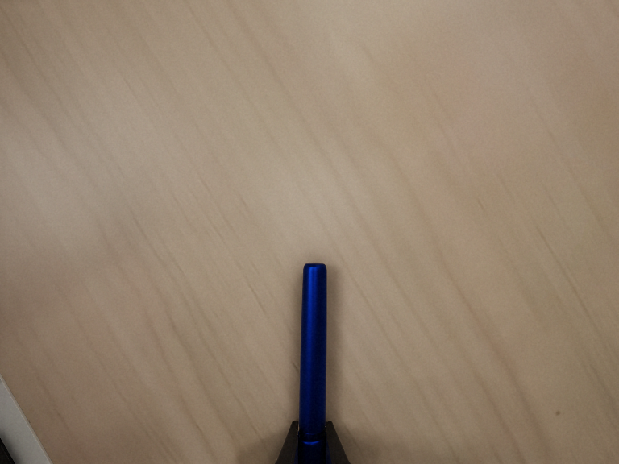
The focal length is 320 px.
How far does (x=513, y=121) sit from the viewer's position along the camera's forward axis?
15.4cm

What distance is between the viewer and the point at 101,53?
5.96 inches

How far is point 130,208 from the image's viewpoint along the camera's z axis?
15.1 centimetres

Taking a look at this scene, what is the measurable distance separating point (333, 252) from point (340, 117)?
64mm

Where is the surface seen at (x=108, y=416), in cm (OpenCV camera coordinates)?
(-9.3, 8.5, 15.0)

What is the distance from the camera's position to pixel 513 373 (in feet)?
0.50

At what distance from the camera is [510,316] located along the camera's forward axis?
0.15 m

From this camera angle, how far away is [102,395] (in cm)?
15.0

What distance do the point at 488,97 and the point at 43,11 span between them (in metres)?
0.21

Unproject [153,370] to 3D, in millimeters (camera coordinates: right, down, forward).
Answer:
(-72, 64, 150)

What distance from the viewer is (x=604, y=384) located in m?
0.15

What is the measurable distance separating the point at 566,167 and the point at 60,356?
0.830 feet

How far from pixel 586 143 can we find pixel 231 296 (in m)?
0.18

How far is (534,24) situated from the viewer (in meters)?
0.15

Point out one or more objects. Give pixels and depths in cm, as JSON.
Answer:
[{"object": "blue pen", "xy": [317, 287], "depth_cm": 13.9}]
